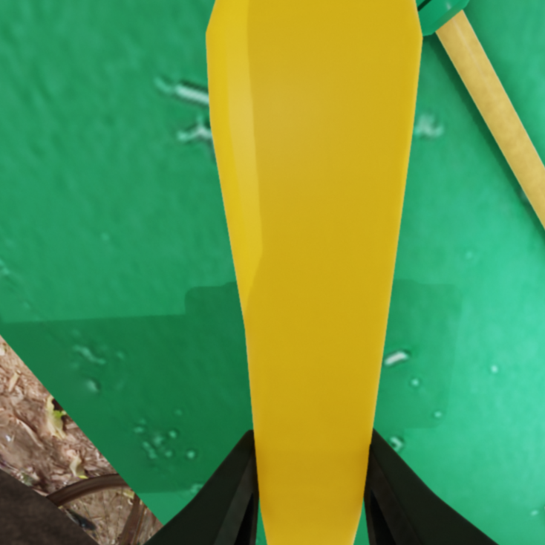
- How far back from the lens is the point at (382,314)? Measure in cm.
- About 7.1 cm.
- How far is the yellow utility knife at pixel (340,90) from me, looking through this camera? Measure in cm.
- About 5.7 cm.
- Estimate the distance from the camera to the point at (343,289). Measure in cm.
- About 6.9 cm.
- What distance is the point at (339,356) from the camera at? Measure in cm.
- About 7.5 cm.
